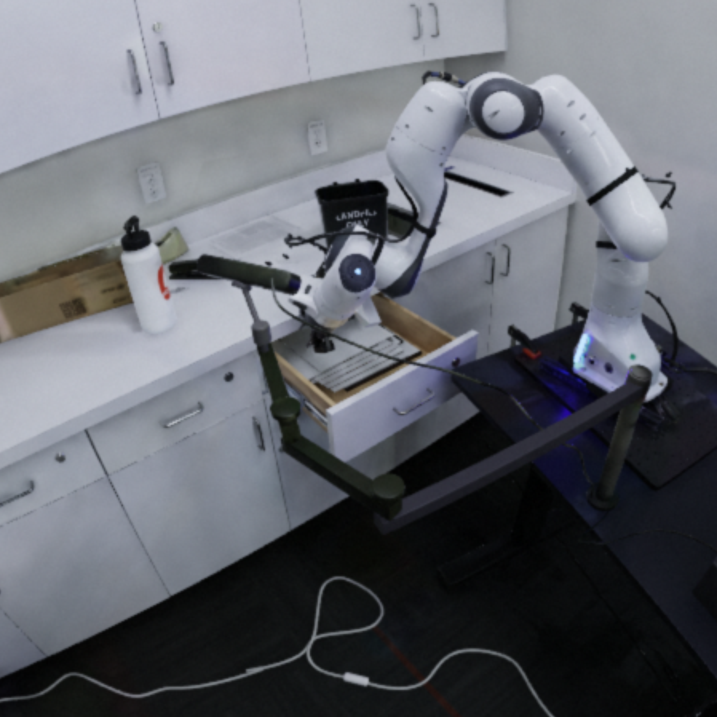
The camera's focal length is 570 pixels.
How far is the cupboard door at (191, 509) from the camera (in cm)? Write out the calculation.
Actual size ≈ 42.1 cm
Opposite edges: (138, 535), (277, 468)
Apparent size = √((277 − 138)² + (535 − 468)²) = 154 px
Depth = focal length × actual size ÷ apparent size = 570 × 42.1 ÷ 154 = 155.8 cm
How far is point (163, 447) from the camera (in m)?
1.315
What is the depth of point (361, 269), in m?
0.994
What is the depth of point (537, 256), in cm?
179.8
